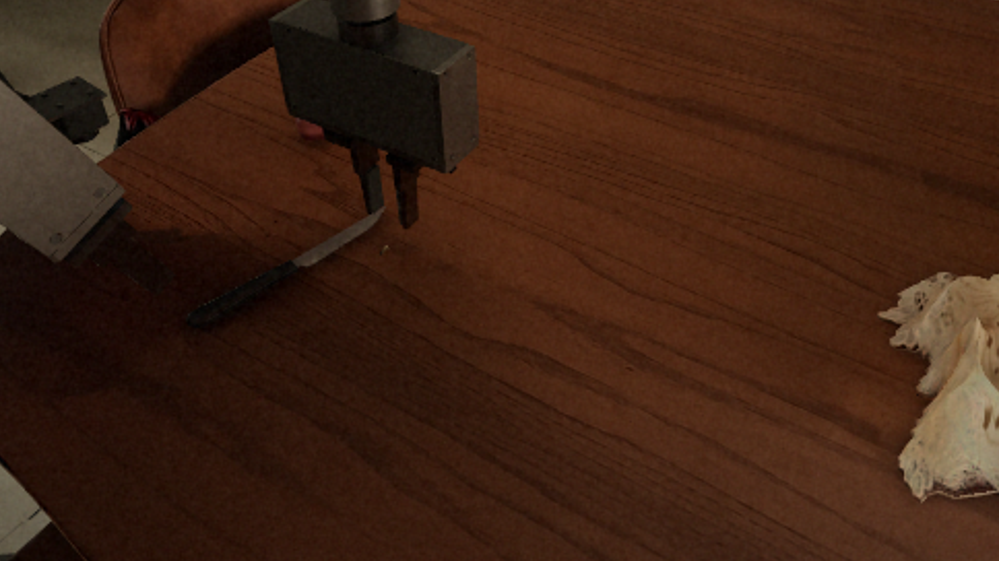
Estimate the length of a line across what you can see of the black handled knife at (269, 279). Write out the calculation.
Actual span ≈ 17.5 cm
Opposite edges: (188, 324), (375, 222)
Span in the image = √((375 - 188)² + (324 - 222)²) = 213 px
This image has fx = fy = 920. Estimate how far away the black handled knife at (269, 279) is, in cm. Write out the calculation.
Depth = focal length · actual span / span in the image = 920 · 17.5 / 213 = 75.6 cm
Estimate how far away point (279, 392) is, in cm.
65.1
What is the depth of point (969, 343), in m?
0.60
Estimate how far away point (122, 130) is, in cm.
94.4
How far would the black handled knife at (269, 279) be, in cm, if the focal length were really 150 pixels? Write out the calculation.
Depth = focal length · actual span / span in the image = 150 · 17.5 / 213 = 12.3 cm
